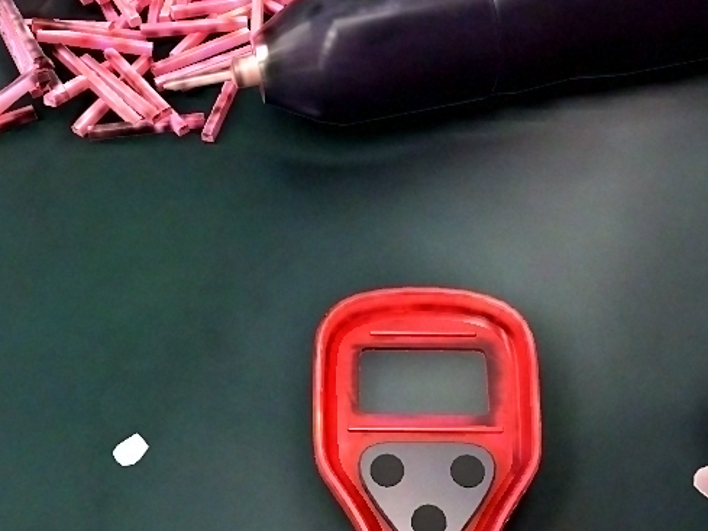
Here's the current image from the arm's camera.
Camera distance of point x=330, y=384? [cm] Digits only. 17.2
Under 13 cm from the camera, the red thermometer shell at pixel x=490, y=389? no
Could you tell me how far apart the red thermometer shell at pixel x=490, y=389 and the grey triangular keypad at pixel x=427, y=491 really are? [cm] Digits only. 2.5
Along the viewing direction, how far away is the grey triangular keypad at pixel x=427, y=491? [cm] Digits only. 15.8
